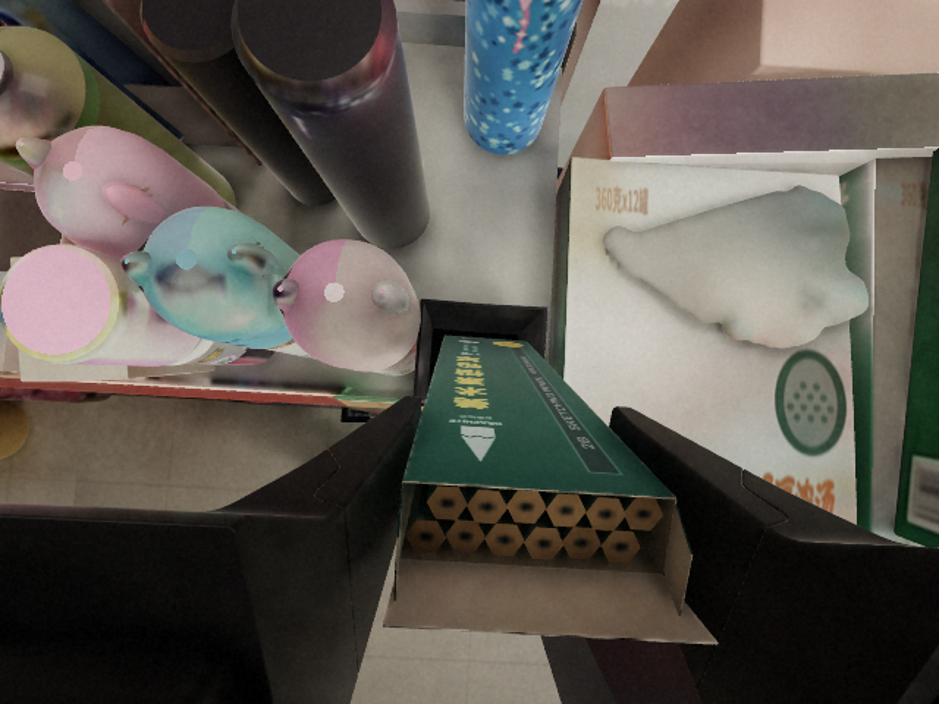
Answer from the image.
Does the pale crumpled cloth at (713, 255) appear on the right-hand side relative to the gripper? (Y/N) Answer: Y
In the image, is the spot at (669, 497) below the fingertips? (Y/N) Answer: Y
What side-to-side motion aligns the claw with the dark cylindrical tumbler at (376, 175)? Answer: Left 6.1 centimetres
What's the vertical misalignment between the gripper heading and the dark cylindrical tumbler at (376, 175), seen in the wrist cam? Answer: Up 5.9 centimetres
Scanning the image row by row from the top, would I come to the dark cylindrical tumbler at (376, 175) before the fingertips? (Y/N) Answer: Y
